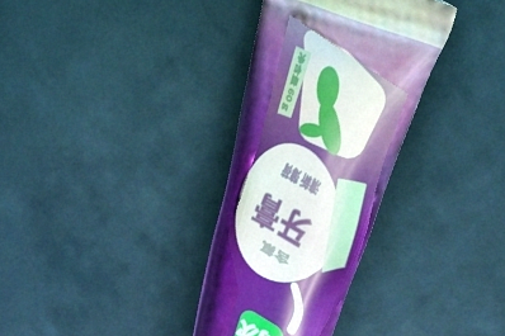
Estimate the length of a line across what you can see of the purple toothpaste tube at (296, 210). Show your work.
Physical size ≈ 4.2 cm
Opposite edges: (227, 184), (368, 238)
Size in the image = sqrt((368 - 227)^2 + (238 - 184)^2) = 151 px
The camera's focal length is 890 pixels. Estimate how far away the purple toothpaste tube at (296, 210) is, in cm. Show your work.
Depth = focal length * physical size / size in the image = 890 * 4.2 / 151 = 24.8 cm
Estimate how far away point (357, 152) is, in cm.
23.9
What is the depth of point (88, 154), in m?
0.27
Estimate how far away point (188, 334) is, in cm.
28.6
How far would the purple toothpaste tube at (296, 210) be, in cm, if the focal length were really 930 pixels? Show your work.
Depth = focal length * physical size / size in the image = 930 * 4.2 / 151 = 25.9 cm
